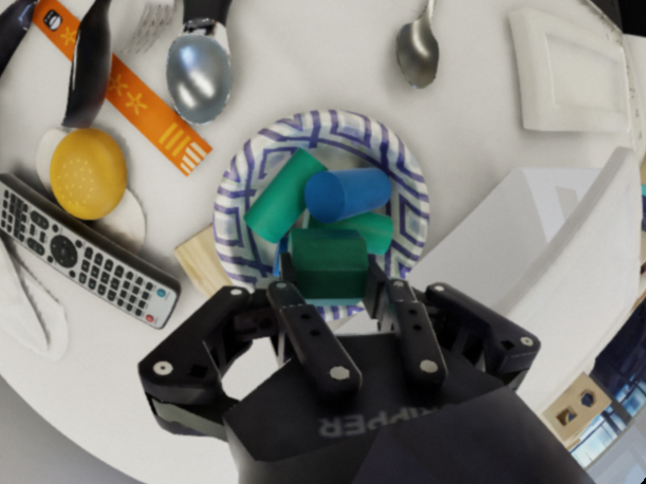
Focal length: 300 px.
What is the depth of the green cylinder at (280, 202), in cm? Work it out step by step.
Physical size ~ 5.9 cm
Endpoints: (256, 234), (316, 159)
Apparent size = sqrt((316 - 256)**2 + (234 - 159)**2) = 96 px
Distance = focal length * physical size / apparent size = 300 * 5.9 / 96 = 18.4 cm
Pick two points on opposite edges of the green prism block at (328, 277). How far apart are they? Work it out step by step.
Physical size ~ 4.3 cm
Endpoints: (328, 229), (328, 306)
Apparent size = 306 - 229 = 77 px
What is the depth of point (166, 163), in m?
0.205
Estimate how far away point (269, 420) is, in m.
0.062
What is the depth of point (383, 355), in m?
0.084
